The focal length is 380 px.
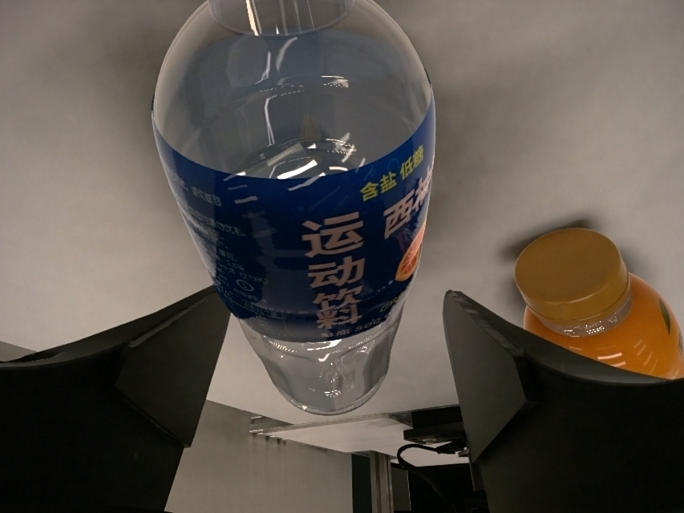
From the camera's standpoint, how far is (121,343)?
0.289 feet

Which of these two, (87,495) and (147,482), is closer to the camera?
(87,495)

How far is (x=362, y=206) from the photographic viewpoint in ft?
0.23

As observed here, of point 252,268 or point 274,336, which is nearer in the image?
point 252,268

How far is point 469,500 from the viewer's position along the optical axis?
1.330 ft

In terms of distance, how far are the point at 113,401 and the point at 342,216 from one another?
0.217 feet

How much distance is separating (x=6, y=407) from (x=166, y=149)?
49mm

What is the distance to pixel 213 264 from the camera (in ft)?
0.30

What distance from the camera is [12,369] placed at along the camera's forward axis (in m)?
0.06

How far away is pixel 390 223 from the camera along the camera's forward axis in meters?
0.08

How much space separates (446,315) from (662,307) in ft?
0.33

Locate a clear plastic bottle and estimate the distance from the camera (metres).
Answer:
(284, 213), 0.068 metres

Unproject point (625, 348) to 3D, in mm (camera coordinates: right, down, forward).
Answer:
(117, 38, 157)

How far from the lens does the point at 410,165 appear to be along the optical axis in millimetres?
72

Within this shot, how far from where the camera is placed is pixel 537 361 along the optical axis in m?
0.08

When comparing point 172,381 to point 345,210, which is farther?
point 172,381

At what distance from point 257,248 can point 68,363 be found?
0.04 m

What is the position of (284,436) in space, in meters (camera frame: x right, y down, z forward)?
(-0.083, 0.260, 0.554)
